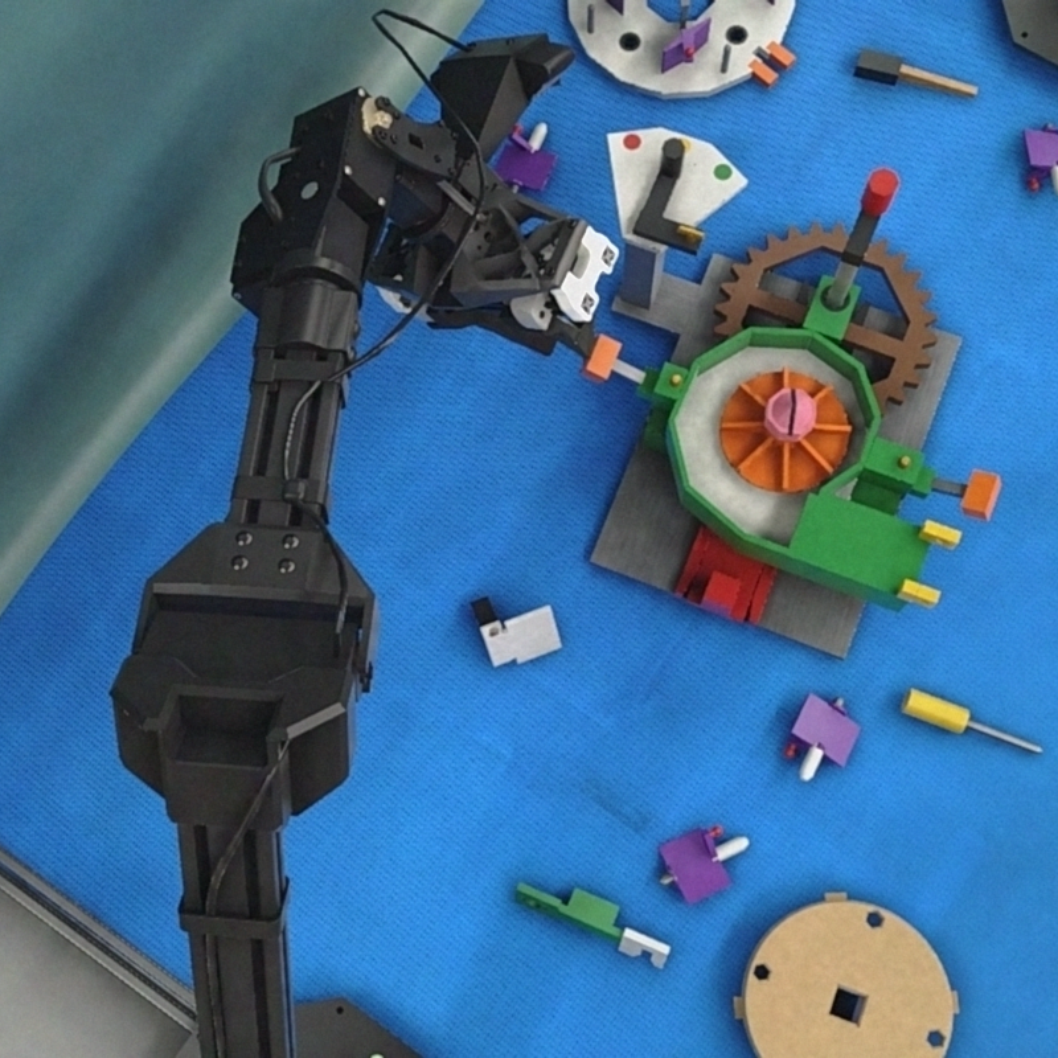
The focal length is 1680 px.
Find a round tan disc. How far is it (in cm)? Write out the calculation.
Pixel: (794, 995)
Edge pixels: (744, 975), (945, 975)
Size in pixels = 945 - 744 = 201 px
Real size: about 11.1 cm
Depth = focal length * real size / size in pixels = 1680 * 11.1 / 201 = 92.8 cm
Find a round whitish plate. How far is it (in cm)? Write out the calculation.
Pixel: (696, 65)
Edge pixels: (581, 49), (785, 49)
Size in pixels = 785 - 581 = 204 px
Real size: about 13.4 cm
Depth = focal length * real size / size in pixels = 1680 * 13.4 / 204 = 110.4 cm
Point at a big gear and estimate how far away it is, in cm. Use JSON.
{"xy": [853, 333], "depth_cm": 104.2}
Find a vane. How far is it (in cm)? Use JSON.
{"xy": [829, 728], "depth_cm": 99.6}
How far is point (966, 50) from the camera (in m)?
1.112
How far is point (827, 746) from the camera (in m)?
0.993
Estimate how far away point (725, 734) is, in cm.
101.4
